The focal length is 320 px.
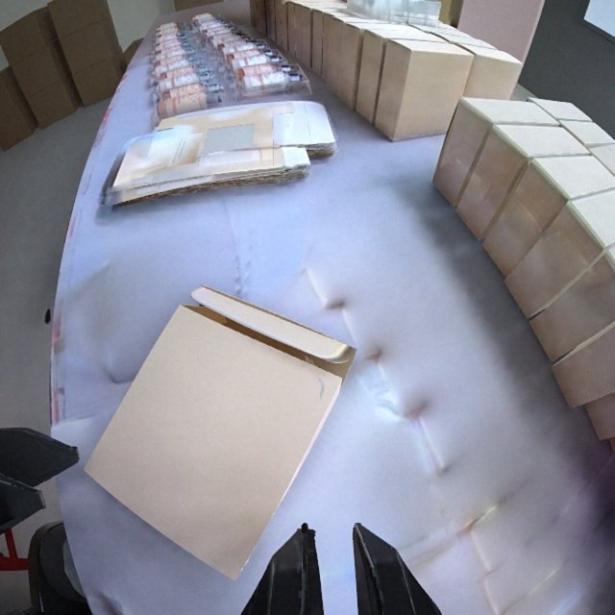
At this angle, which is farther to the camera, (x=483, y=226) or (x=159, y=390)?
(x=483, y=226)

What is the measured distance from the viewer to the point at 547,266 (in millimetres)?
163

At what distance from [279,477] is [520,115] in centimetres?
29.0

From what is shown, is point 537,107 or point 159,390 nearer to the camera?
point 159,390

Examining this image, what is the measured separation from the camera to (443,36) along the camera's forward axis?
24.5 cm

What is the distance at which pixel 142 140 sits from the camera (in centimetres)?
26.0

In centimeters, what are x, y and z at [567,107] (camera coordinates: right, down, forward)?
(27.8, -21.5, 21.2)

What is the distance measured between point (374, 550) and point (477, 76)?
1.331 ft

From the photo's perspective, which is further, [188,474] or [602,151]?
[602,151]

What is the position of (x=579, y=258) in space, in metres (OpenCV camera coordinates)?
(0.158, -0.028, 0.136)

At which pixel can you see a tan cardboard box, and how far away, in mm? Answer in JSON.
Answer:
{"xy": [417, 88], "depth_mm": 242}

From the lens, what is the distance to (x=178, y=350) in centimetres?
14.7

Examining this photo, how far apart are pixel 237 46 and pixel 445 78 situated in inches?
14.11

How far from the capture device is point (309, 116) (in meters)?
0.270

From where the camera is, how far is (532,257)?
0.174 meters

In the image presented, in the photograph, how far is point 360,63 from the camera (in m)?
0.274

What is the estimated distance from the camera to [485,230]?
216 mm

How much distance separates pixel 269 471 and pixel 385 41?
346mm
